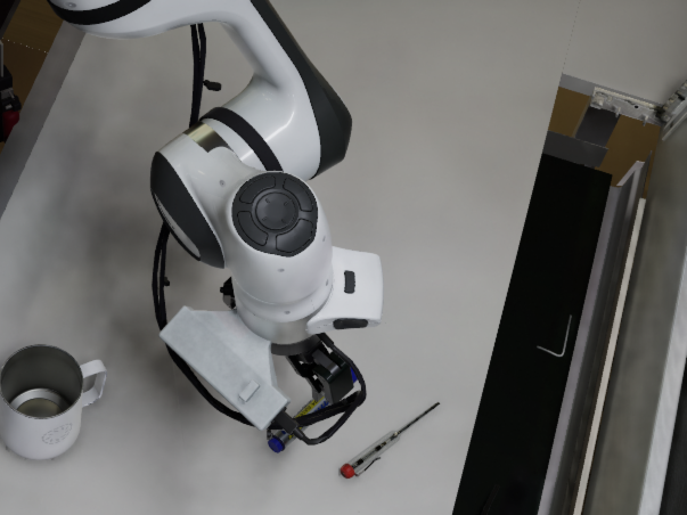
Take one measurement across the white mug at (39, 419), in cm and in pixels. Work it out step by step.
Real size ≈ 12.1 cm
Opposite edges: (27, 459), (61, 348)
Size in the image = sqrt((61 - 27)^2 + (459 - 348)^2) = 116 px
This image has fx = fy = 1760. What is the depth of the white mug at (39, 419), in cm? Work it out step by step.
Distance = focal length * real size / size in the image = 1760 * 12.1 / 116 = 183.6 cm
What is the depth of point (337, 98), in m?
1.486
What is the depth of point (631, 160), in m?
3.021
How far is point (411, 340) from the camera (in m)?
1.922
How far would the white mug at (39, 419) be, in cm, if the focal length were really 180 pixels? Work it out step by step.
Distance = focal length * real size / size in the image = 180 * 12.1 / 116 = 18.8 cm
